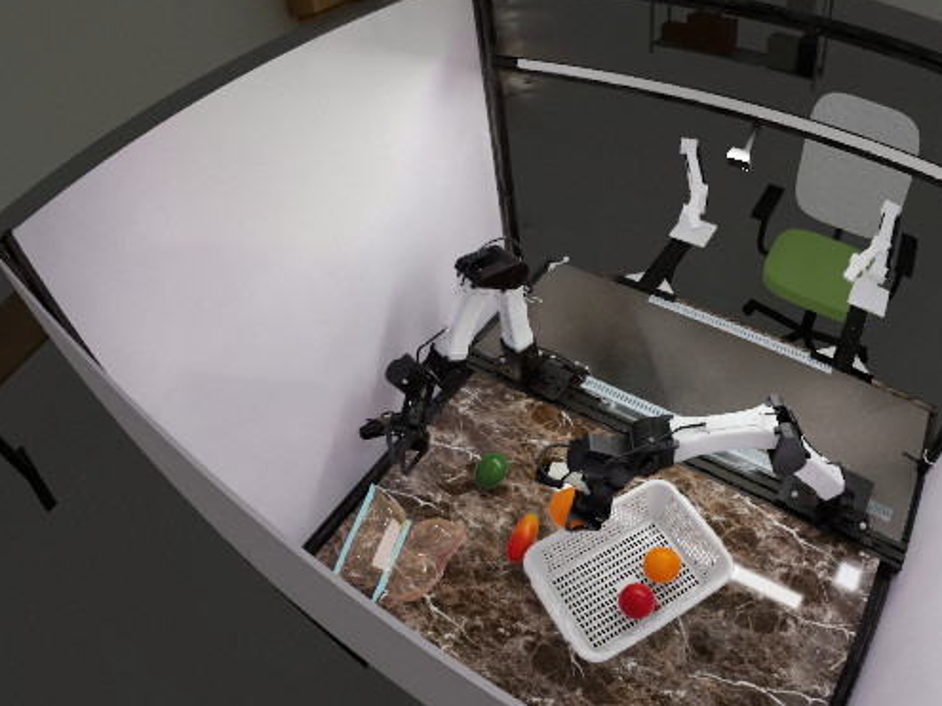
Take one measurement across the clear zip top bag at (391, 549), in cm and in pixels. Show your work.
Real span ≈ 20.5 cm
Edges: (350, 531), (442, 573)
Span in pixels = √((442 − 350)² + (573 − 531)²) = 101 px
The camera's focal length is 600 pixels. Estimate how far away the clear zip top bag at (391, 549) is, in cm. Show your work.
Depth = focal length × real span ÷ span in pixels = 600 × 20.5 ÷ 101 = 121.8 cm
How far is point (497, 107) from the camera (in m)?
1.269
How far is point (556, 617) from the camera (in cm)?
104.9
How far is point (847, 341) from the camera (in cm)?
151.8
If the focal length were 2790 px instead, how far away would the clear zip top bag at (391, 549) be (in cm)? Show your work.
Depth = focal length × real span ÷ span in pixels = 2790 × 20.5 ÷ 101 = 566.3 cm
